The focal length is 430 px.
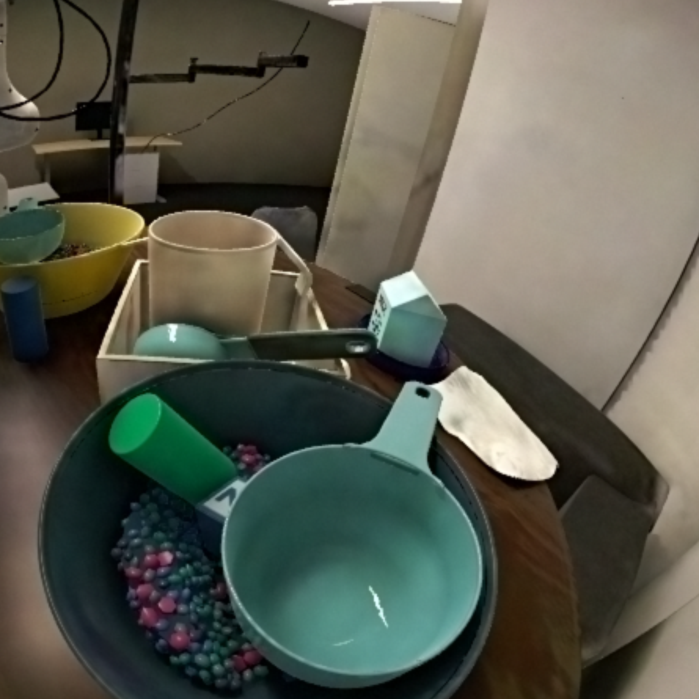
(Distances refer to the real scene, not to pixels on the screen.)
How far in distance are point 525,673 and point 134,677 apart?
19.4 cm

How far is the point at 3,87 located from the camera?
0.495 m

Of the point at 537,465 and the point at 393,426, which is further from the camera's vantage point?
the point at 537,465

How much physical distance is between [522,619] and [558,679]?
0.143ft

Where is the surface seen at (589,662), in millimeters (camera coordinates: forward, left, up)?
(1020, -892, -976)

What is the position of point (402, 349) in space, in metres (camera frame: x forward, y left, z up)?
(0.358, -0.045, 0.001)

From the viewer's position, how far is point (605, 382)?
1290mm

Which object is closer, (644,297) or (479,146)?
(644,297)

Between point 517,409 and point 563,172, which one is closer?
point 517,409

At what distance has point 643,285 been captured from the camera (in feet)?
3.768

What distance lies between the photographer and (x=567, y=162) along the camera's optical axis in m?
1.249

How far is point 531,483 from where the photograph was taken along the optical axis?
0.299 metres

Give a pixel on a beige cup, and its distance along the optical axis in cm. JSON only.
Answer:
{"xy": [230, 264], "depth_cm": 22.4}

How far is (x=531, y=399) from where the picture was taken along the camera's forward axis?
1.138 meters

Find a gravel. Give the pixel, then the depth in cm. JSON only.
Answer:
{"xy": [153, 542], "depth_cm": 14.9}

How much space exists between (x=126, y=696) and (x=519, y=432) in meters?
0.336

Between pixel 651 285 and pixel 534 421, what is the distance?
60.7cm

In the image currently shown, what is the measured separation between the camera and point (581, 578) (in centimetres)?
66.6

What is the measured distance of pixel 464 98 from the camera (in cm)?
148.3

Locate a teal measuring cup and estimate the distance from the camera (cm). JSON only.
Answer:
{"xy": [316, 525], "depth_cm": 17.7}
